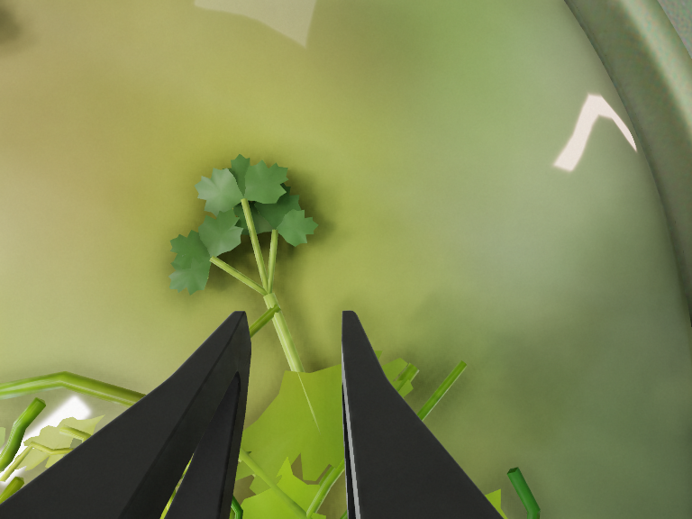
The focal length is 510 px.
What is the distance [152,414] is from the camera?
83 millimetres

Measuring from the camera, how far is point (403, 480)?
0.068 m

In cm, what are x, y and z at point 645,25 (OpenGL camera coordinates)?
(9.7, 7.5, -16.3)

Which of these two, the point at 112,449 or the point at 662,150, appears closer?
the point at 112,449

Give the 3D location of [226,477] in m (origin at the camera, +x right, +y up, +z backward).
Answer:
(-0.026, -0.047, -0.110)

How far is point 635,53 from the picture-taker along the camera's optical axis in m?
0.168

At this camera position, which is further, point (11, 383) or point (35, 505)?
point (11, 383)

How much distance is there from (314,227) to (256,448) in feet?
0.230

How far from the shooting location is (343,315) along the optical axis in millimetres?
121

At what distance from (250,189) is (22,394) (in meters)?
0.095

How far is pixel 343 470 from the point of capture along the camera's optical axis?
0.502 feet

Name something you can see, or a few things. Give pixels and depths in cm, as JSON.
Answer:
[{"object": "coriander sprig", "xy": [221, 188], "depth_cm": 16.2}]

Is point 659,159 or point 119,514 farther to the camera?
point 659,159

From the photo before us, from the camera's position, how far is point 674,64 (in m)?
0.159

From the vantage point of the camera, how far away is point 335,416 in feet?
0.508

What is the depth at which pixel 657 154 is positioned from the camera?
0.562 feet

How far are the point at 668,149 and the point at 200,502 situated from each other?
173 mm
